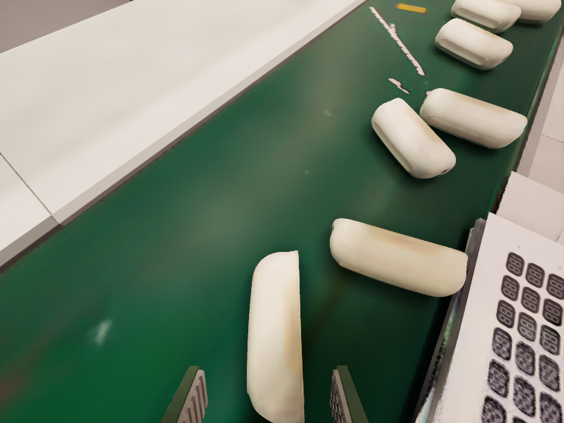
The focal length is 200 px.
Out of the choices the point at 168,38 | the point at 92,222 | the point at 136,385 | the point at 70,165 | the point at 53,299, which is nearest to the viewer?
the point at 136,385

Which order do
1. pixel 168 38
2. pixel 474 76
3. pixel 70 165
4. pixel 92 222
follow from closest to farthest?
pixel 92 222, pixel 70 165, pixel 474 76, pixel 168 38

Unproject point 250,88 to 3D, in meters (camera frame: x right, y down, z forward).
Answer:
(-0.050, -0.191, 0.305)

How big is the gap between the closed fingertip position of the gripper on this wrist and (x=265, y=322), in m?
0.037

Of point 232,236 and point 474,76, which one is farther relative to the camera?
point 474,76

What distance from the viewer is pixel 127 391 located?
0.149 meters

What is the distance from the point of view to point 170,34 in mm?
367

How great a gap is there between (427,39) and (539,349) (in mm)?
484

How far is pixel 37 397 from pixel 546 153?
0.558m

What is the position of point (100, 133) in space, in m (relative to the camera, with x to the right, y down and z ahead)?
(-0.239, -0.103, 0.258)

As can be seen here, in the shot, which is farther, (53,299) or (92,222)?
(92,222)

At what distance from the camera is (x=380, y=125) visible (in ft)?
0.778

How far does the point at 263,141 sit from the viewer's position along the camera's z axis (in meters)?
0.258

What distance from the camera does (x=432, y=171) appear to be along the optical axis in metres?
0.209

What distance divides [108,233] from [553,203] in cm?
47.2

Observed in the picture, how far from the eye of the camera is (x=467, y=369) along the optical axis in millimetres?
137

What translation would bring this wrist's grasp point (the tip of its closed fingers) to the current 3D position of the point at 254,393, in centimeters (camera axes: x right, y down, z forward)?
(-1.1, 3.0, 2.4)

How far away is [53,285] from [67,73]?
0.344 metres

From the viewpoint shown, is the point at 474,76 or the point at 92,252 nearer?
the point at 92,252

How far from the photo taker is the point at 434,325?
16.7 cm

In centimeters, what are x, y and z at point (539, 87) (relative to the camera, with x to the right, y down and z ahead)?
(39.9, -19.3, 30.5)

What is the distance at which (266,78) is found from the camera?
12.47 inches

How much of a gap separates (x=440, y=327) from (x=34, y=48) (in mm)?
712

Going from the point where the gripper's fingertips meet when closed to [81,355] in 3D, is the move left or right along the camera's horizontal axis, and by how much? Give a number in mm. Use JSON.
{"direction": "left", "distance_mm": 155}

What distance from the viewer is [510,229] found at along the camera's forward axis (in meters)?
0.180

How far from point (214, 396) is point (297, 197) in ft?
0.602

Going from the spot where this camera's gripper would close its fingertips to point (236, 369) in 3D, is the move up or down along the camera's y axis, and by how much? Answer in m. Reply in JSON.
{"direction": "down", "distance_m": 0.037}
